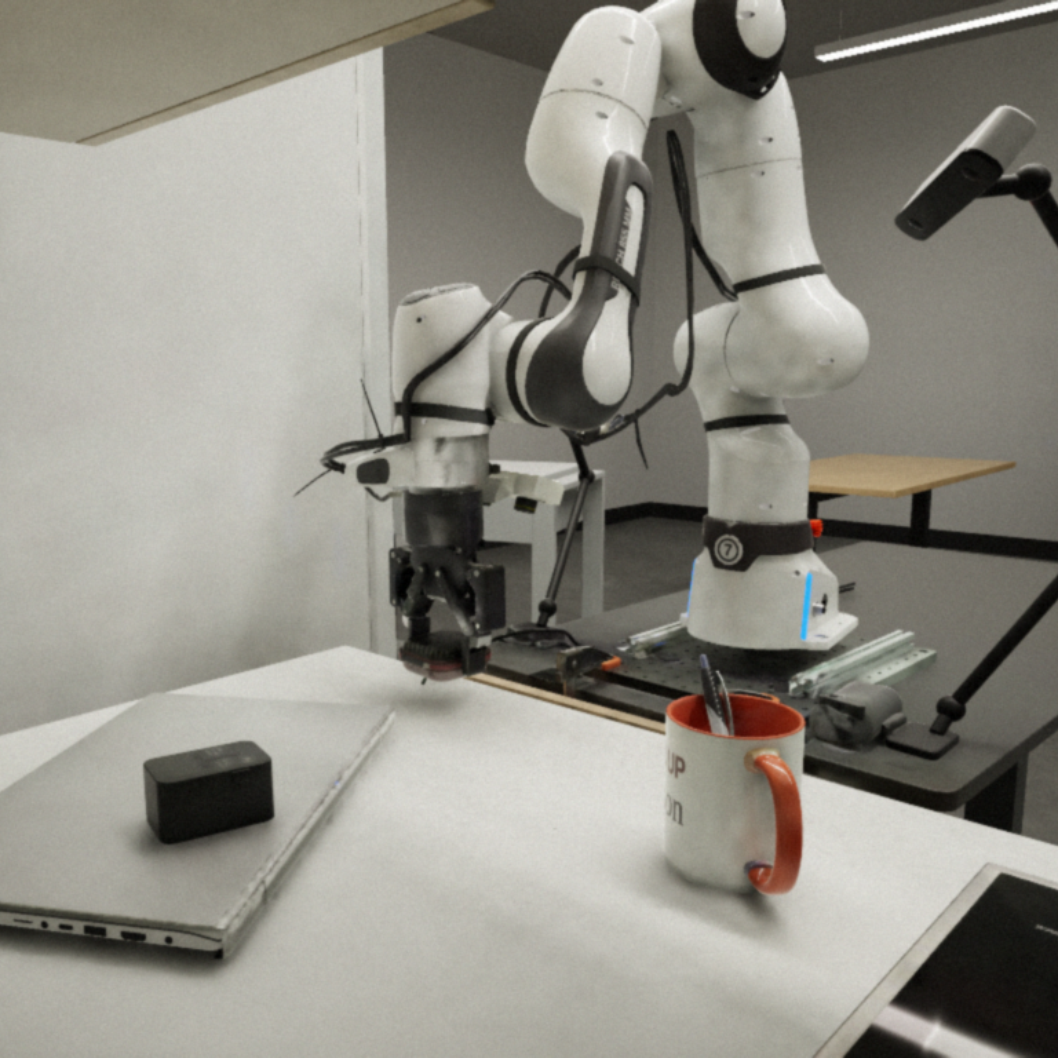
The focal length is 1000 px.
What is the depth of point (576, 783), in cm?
75.9
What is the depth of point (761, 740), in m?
0.581
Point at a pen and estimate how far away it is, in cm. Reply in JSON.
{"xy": [717, 723], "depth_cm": 64.1}
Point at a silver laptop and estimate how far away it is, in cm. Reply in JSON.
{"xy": [99, 847], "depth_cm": 61.8}
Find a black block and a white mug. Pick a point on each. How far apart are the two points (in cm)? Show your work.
Black block: pixel (179, 790), depth ~ 61.8 cm
White mug: pixel (715, 838), depth ~ 59.6 cm
Difference across the image ~ 32.5 cm
Depth difference = 61.8 - 59.6 = 2.2 cm
Total distance = sqrt(difference across the image**2 + depth difference**2) = sqrt(32.5**2 + 2.2**2) = 32.6 cm
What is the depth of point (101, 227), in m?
0.960
